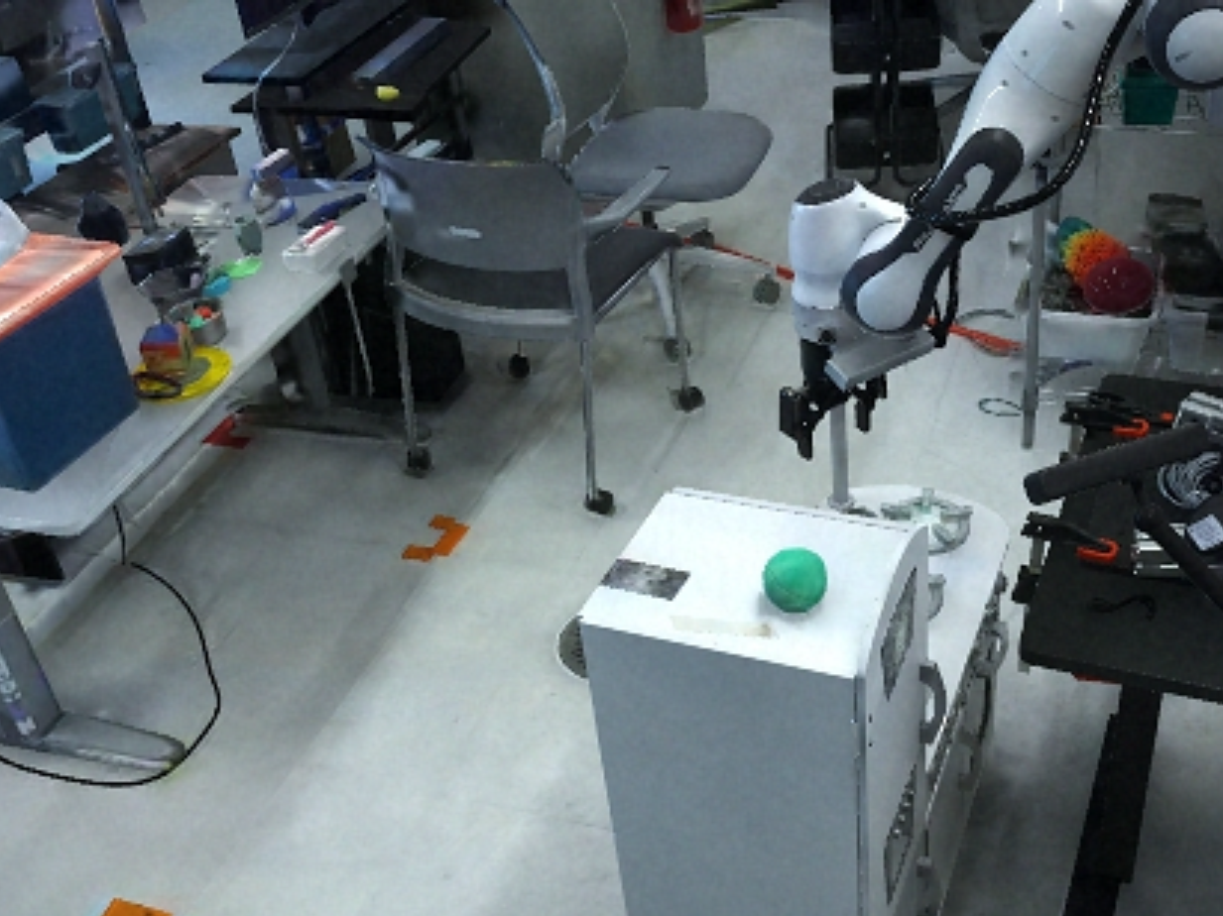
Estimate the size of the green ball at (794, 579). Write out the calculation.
True size: about 6.5 cm
Edge pixels: (761, 579), (826, 579)
Size in the image = 826 - 761 = 65 px
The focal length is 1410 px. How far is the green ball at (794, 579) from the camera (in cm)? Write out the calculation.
Depth = focal length * true size / size in the image = 1410 * 6.5 / 65 = 141.0 cm
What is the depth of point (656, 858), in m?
1.642
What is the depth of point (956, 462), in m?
3.039
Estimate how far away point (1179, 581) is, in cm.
160.5
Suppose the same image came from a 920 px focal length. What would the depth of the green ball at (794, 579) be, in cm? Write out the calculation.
Depth = focal length * true size / size in the image = 920 * 6.5 / 65 = 92.0 cm
